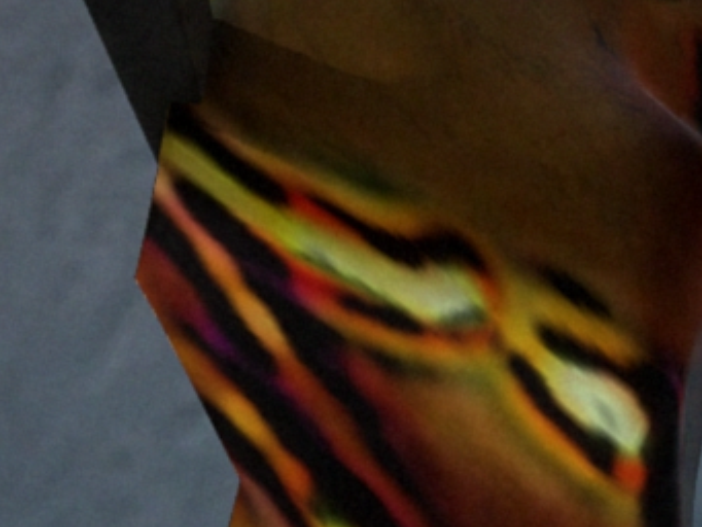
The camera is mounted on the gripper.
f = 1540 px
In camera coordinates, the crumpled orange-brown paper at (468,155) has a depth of 4.7 in.
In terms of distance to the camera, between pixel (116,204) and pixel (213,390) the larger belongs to pixel (116,204).
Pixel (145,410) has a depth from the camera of 8.2 in.
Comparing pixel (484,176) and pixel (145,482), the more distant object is pixel (145,482).
